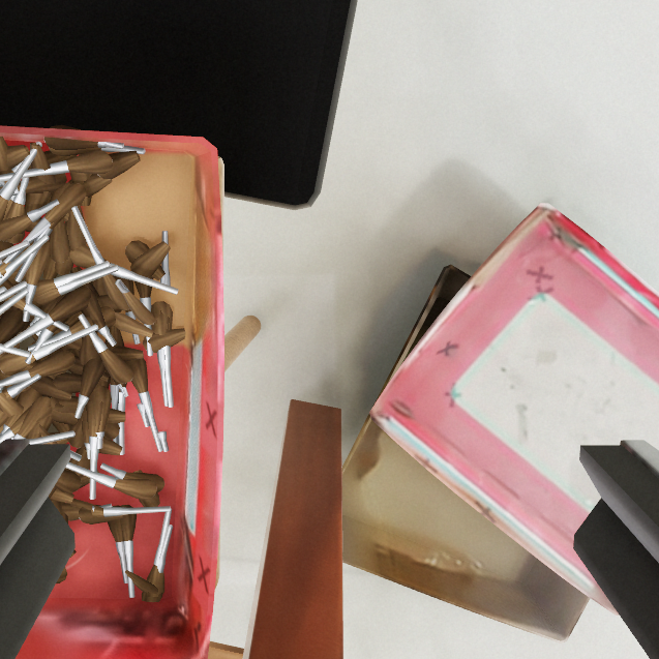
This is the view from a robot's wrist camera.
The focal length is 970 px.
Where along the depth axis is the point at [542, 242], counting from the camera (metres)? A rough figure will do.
0.87 meters
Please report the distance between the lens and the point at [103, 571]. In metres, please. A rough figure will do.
0.46 meters
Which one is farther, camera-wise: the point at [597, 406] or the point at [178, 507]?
The point at [597, 406]
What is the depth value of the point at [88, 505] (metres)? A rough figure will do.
0.44 meters
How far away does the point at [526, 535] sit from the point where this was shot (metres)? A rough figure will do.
0.90 meters
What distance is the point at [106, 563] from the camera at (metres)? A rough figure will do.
0.46 meters
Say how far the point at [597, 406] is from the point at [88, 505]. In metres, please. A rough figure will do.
0.59 meters
